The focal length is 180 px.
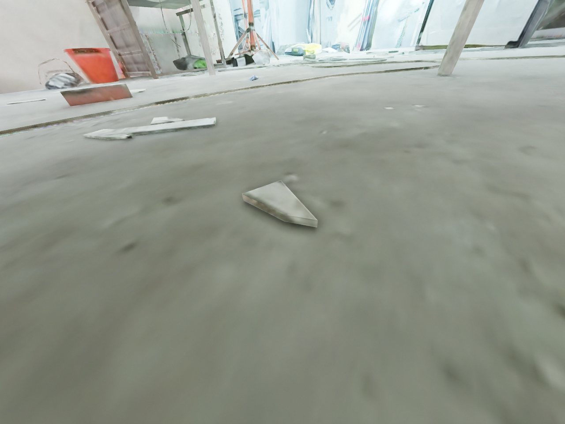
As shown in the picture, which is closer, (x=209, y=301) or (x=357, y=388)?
(x=357, y=388)

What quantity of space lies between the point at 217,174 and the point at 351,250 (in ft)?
0.52

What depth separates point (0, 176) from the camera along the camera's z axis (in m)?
0.23

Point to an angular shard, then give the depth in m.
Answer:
(268,195), 0.151 m

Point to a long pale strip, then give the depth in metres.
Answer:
(175, 126), 0.338 metres

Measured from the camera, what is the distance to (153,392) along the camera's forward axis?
72mm

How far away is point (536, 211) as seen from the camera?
13.0 centimetres

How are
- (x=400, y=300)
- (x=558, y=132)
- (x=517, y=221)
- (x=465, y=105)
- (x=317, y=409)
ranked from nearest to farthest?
(x=317, y=409) < (x=400, y=300) < (x=517, y=221) < (x=558, y=132) < (x=465, y=105)

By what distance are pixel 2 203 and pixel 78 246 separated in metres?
0.15

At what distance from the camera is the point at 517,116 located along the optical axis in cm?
27.4

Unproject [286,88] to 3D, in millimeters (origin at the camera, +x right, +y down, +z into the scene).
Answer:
(14, -419, 616)

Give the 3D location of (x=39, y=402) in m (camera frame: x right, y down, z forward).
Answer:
(-0.096, 0.075, 0.072)

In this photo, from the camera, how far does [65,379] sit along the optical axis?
0.252 ft

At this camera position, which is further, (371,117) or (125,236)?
(371,117)

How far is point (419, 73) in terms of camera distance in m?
0.68

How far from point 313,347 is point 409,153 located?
22.2 cm

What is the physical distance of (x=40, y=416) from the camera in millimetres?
69

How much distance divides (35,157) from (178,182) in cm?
28.2

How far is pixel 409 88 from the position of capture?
1.579 ft

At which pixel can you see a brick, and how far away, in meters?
[105, 91], 0.635 meters
